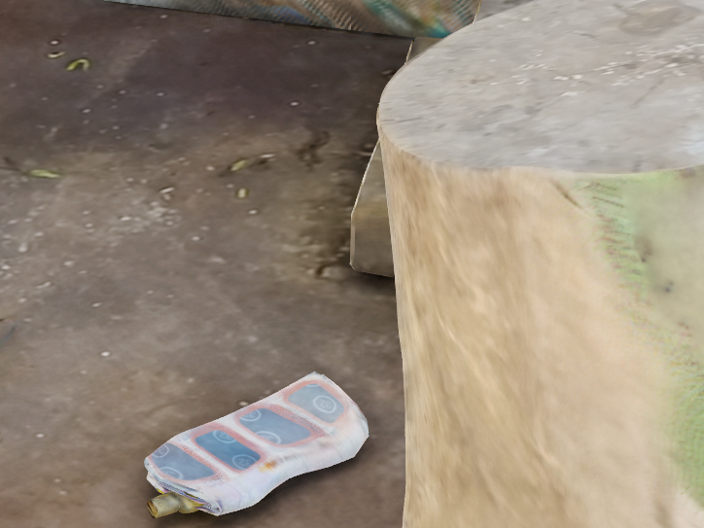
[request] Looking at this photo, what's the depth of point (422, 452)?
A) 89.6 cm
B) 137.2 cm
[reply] A)
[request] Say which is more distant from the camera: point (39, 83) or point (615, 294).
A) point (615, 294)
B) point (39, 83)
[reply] B)
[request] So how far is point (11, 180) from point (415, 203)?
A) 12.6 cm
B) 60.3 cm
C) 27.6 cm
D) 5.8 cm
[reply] B)
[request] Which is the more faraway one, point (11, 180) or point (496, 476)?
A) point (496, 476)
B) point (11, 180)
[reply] B)
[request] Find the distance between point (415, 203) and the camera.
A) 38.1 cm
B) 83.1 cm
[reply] B)
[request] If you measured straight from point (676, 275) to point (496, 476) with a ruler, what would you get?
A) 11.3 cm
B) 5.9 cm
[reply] A)
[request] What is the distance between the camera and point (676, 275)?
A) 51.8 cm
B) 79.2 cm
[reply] B)
